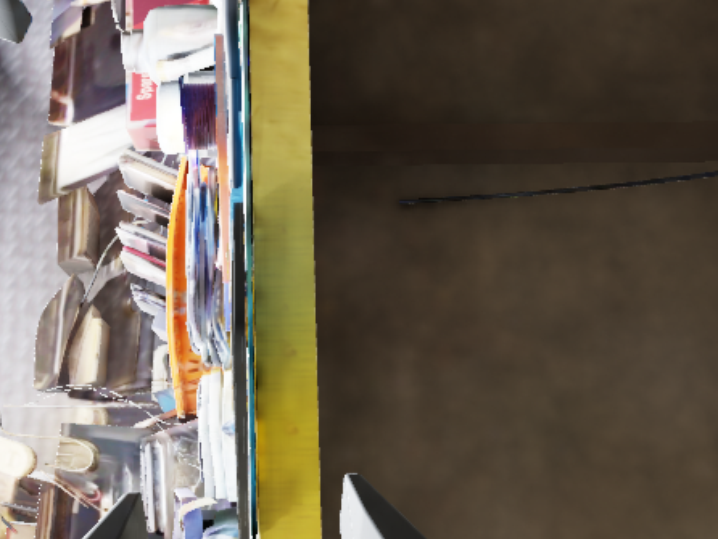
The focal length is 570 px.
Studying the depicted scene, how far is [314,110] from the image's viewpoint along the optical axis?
0.818 meters

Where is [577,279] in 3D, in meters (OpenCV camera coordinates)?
(0.265, 0.026, 0.805)

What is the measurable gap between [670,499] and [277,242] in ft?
2.389

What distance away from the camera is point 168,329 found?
0.519m

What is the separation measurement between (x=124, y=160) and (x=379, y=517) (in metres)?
0.567

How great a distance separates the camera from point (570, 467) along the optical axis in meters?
0.719

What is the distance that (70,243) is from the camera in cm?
62.2

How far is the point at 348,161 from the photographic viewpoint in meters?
0.784

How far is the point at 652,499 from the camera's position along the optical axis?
28.55 inches

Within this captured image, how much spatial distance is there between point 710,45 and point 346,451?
751 millimetres

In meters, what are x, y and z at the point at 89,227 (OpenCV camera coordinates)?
(-0.314, -0.045, 0.636)

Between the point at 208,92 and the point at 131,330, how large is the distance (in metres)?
0.418

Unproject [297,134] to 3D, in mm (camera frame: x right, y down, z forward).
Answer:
(-24, -43, 205)

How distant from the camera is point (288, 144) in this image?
0.203 meters

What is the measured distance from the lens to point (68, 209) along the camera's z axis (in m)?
0.635

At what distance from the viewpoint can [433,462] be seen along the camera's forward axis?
68.8 cm
